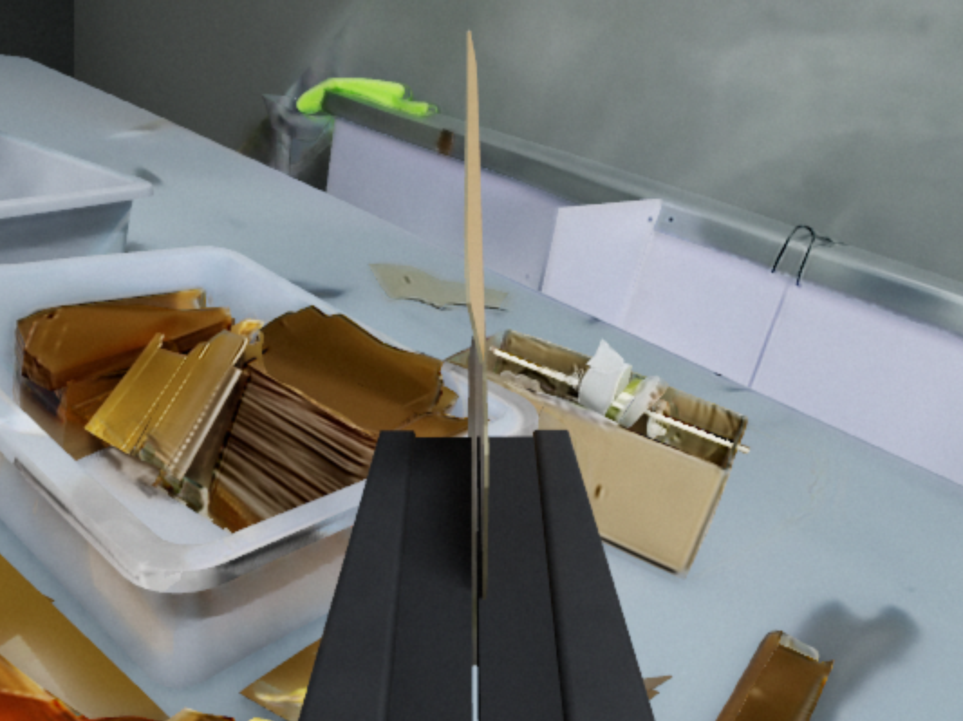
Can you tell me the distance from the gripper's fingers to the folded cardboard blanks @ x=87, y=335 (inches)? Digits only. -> 16.7
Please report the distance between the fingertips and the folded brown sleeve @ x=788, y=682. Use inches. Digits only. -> 14.4
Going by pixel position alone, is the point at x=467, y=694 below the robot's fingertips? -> yes
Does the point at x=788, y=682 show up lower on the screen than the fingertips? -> yes
